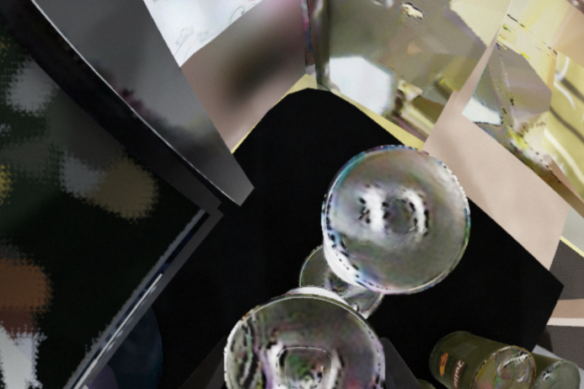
1. Say how far the tool tip is from the olive green can @ x=498, y=388. (in cm) Use a full sentence.
The olive green can @ x=498, y=388 sits 15.7 centimetres from the gripper's fingertips.
